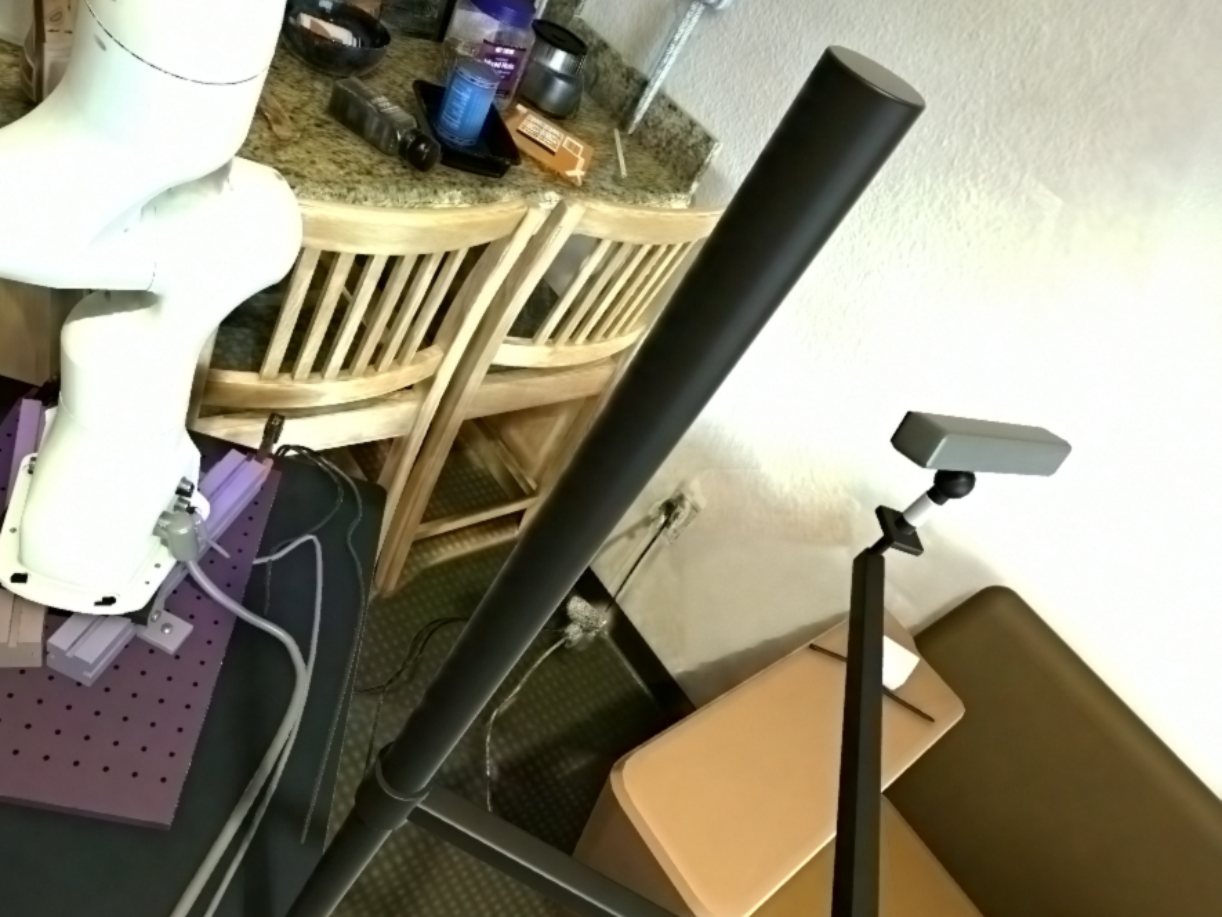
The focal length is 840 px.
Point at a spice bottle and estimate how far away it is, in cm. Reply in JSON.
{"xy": [381, 124], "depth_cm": 122.0}
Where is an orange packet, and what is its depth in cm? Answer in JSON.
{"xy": [522, 129], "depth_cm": 143.5}
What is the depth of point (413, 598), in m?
1.945
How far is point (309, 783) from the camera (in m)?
0.831
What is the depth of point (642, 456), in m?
0.244
